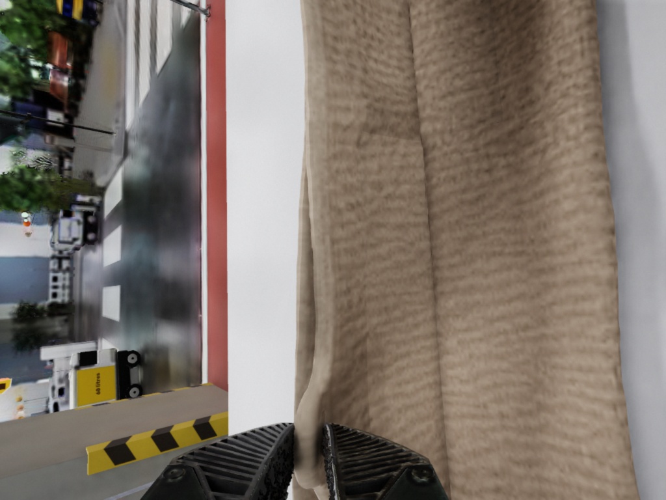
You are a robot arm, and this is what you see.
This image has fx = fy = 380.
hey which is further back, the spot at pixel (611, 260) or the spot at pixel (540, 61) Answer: spot at pixel (540, 61)
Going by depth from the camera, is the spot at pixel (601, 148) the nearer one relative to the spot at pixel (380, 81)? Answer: yes
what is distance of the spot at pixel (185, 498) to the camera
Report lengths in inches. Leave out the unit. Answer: 3.3
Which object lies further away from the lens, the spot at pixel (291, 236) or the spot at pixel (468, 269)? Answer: spot at pixel (291, 236)
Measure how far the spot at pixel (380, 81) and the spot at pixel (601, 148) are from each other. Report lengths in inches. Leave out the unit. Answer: 4.0
